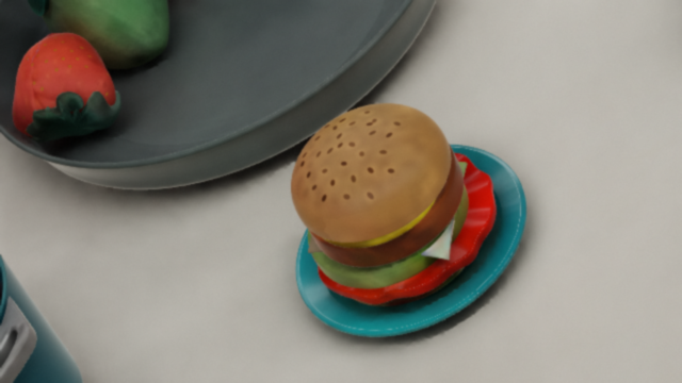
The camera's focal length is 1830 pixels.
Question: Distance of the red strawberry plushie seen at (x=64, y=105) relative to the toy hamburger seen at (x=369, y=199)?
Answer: 0.212 metres

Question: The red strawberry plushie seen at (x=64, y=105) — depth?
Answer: 0.851 metres

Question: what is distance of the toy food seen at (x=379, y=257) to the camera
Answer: 0.711 metres

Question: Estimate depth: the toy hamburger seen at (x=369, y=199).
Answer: 0.697 metres

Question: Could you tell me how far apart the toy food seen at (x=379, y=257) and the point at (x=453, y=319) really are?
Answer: 0.041 metres

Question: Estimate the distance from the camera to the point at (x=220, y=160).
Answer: 0.810 metres

